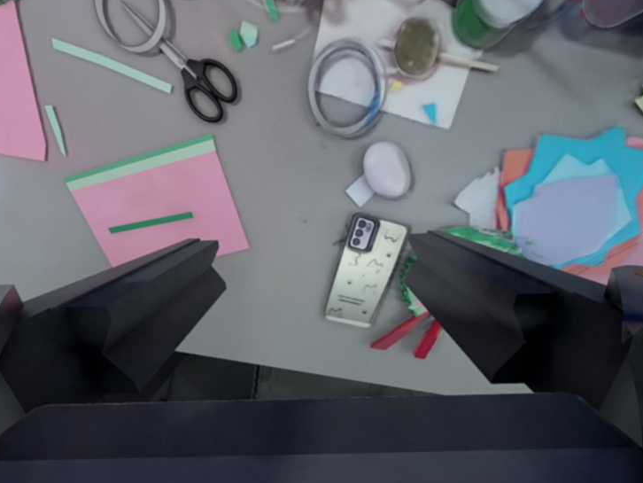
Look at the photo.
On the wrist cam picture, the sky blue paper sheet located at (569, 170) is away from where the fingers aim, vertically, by 4.3 cm up.
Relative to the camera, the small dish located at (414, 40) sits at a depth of 25.4 cm.
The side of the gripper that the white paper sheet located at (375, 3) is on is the right.
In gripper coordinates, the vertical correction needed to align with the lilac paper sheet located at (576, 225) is 2.2 cm down.
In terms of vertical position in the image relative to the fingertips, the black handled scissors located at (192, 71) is further up.
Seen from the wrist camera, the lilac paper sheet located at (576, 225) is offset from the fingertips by 33.7 cm to the right.
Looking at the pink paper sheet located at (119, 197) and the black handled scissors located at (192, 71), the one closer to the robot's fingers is the black handled scissors.
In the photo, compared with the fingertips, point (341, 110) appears higher.
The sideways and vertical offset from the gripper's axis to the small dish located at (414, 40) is 10.2 cm to the right and 16.8 cm up.
